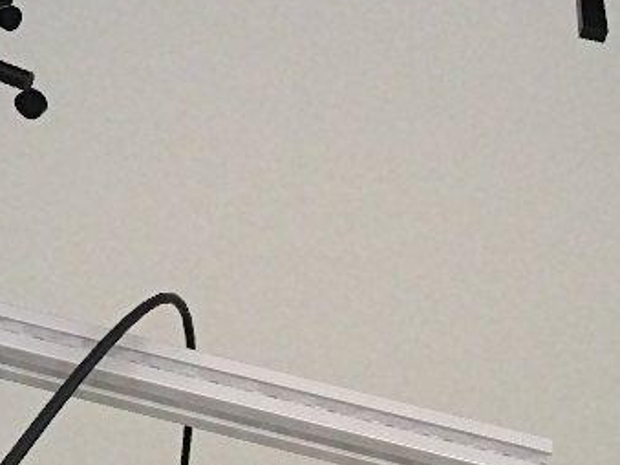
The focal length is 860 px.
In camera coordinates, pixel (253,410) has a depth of 30 cm.
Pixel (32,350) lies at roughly 31 cm from the camera.
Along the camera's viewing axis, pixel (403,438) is 30 cm out.
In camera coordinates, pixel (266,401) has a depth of 30 cm.
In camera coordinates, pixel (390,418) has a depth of 31 cm.
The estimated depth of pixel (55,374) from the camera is 32 cm.
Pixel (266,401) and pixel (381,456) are 5 cm apart.
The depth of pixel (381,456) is 31 cm.
